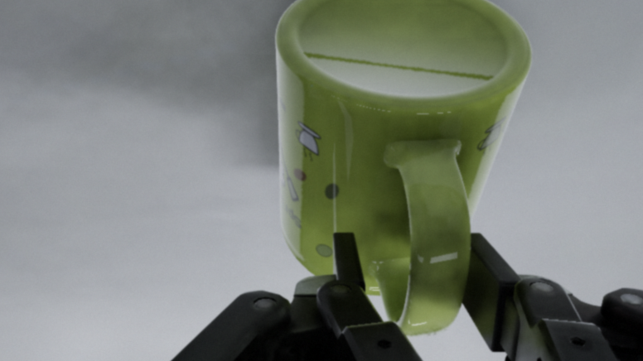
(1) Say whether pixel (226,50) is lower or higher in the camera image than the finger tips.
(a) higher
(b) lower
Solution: a
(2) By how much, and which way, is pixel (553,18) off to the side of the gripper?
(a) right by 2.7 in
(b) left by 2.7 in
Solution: a
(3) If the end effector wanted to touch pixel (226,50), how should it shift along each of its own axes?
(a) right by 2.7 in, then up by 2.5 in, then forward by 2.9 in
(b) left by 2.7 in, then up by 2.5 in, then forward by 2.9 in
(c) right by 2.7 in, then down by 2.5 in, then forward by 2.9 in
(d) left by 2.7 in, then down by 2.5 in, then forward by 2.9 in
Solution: b
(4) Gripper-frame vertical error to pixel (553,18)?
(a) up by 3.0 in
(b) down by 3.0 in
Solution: a
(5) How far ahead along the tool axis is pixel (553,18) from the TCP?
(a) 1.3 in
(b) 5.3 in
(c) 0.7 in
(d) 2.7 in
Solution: d
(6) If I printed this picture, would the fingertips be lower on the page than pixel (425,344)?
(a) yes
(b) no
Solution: b
